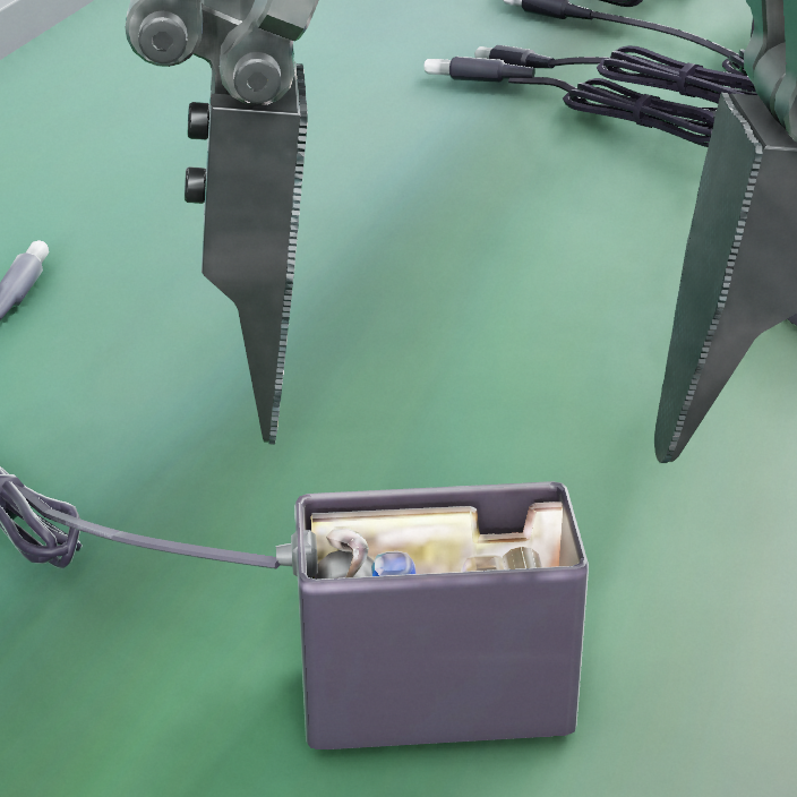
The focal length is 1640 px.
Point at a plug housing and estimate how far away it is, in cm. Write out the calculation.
Pixel: (384, 643)
Edges: (300, 622), (585, 606)
Size in pixels = sqrt((585 - 300)**2 + (622 - 606)**2) = 285 px
Physical size ~ 4.9 cm
Distance = focal length * physical size / size in pixels = 1640 * 4.9 / 285 = 28.2 cm
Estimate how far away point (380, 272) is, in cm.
45.2
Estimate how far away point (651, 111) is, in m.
0.508
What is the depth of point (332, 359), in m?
0.413
